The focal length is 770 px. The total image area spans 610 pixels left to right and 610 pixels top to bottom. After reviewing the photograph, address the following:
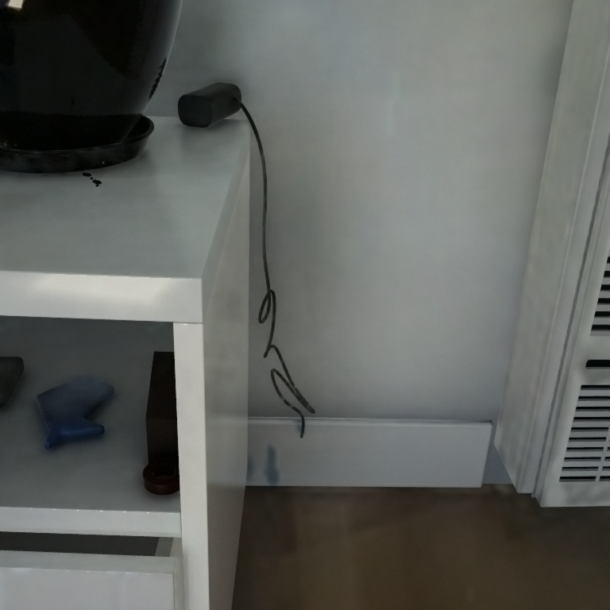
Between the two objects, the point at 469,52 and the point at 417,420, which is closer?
the point at 469,52

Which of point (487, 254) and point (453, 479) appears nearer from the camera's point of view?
point (487, 254)

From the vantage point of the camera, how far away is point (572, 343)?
971mm

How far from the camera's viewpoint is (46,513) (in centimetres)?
58.1

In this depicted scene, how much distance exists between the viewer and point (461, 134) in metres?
0.982

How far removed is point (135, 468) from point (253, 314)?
480 mm

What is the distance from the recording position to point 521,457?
3.535 ft

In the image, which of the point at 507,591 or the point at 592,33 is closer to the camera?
the point at 592,33

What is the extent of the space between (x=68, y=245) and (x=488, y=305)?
70.5 centimetres

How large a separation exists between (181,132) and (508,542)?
29.30 inches

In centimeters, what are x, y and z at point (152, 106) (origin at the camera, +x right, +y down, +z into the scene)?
(-18.9, -24.6, 95.3)

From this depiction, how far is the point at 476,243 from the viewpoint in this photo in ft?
3.444

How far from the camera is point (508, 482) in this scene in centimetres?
123.7

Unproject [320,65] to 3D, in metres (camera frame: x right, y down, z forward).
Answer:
(0.019, -0.293, 0.938)

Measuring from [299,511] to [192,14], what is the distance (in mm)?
715

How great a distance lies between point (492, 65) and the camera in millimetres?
945

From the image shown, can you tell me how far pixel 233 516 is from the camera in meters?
0.873
